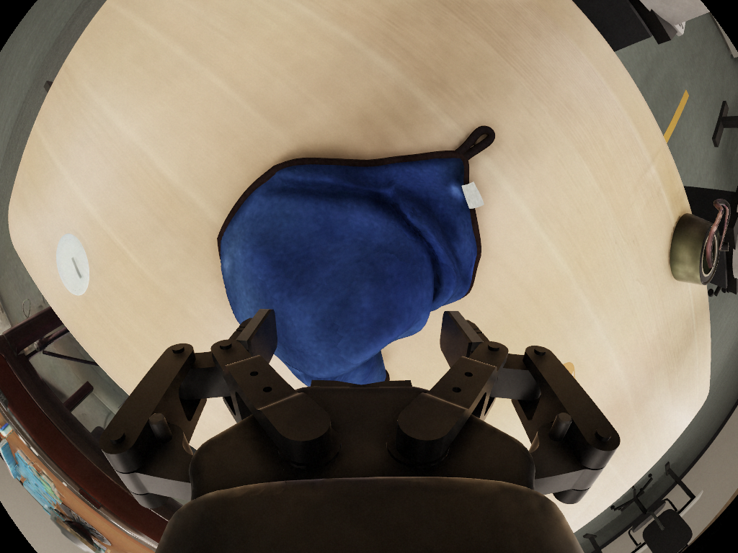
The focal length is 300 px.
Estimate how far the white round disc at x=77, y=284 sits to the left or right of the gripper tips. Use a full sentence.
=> Seen from the wrist camera, the white round disc is offset from the fingertips by 32.7 cm to the left.
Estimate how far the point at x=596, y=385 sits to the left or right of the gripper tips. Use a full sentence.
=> Seen from the wrist camera, the point at x=596, y=385 is offset from the fingertips by 30.7 cm to the right.
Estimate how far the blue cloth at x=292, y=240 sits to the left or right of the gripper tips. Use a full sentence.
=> Seen from the wrist camera, the blue cloth is offset from the fingertips by 4.3 cm to the left.
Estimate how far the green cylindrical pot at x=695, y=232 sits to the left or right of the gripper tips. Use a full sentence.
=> Seen from the wrist camera, the green cylindrical pot is offset from the fingertips by 41.2 cm to the right.
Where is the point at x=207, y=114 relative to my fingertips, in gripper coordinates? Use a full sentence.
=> Using the gripper's own axes, the move from the fingertips to the point at x=207, y=114 is 12.4 cm to the left, 14.1 cm up and 8.8 cm forward.
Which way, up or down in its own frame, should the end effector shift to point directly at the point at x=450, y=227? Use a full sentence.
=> For pointing at the point at x=450, y=227, the required vertical shift in the gripper frame is up.
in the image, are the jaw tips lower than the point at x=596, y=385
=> No.
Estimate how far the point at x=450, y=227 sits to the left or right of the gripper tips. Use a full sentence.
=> Seen from the wrist camera, the point at x=450, y=227 is offset from the fingertips by 7.0 cm to the right.
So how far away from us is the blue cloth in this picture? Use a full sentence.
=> The distance from the camera to the blue cloth is 19.0 cm.
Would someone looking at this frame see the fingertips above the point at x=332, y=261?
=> No.
